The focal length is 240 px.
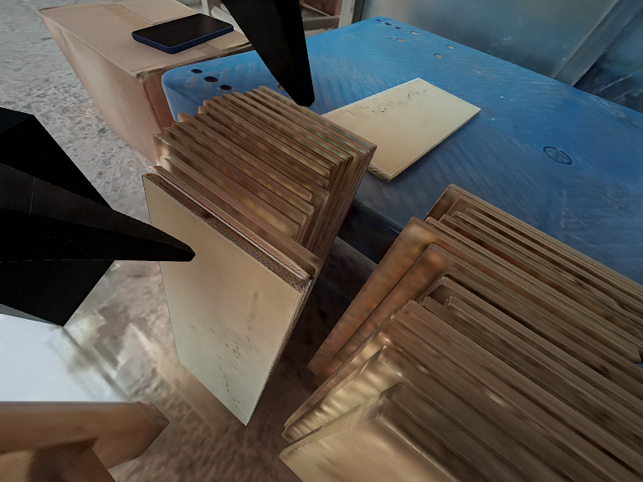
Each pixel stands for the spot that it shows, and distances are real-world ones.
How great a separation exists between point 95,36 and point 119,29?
3.6 cm

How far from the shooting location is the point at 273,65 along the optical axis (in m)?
0.107

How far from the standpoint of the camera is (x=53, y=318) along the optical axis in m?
0.276

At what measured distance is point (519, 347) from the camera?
96 mm

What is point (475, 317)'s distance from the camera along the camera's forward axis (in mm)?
101

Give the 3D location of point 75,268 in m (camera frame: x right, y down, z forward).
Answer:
(-0.294, 0.033, 0.290)

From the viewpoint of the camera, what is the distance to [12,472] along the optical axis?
115 millimetres

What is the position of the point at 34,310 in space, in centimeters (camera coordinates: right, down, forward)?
(-30.2, 7.3, 25.5)

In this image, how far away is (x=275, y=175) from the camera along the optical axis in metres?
0.141

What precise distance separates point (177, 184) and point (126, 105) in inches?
14.15

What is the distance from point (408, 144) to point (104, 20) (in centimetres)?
47.1

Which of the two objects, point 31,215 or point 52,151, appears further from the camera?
point 52,151

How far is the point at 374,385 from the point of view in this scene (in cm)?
9.5

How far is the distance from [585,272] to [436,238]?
79mm

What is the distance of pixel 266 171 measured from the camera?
142 mm

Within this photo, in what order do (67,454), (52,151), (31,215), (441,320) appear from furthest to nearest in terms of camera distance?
(52,151)
(67,454)
(441,320)
(31,215)

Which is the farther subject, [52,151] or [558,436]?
[52,151]
